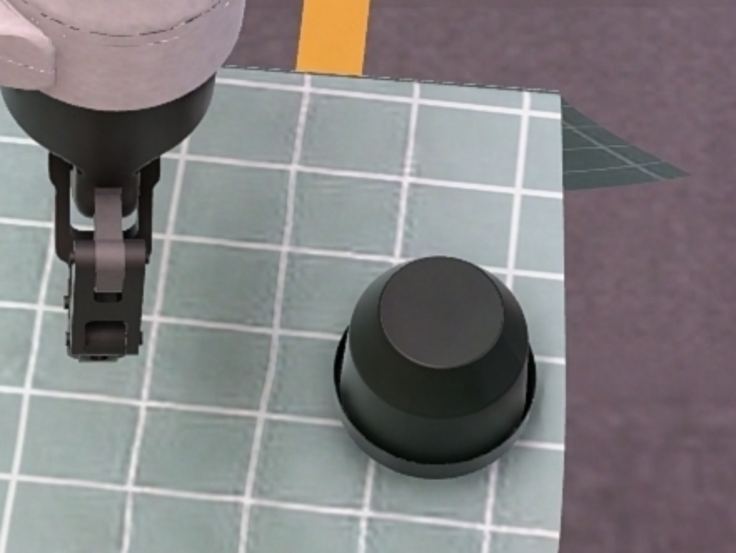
1. What distance is the black round dice tray at pixel (413,470) from the camera at? In m, please. Answer in JSON.
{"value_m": 1.41}
2. Depth to pixel (69,393), please. In m, please. Answer in JSON.
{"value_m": 1.43}
3. Find the depth of pixel (466,505). In m, please. Answer in JSON.
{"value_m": 1.41}
4. Give me the depth of pixel (219,72). In m, please. Answer in JSON.
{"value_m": 1.51}
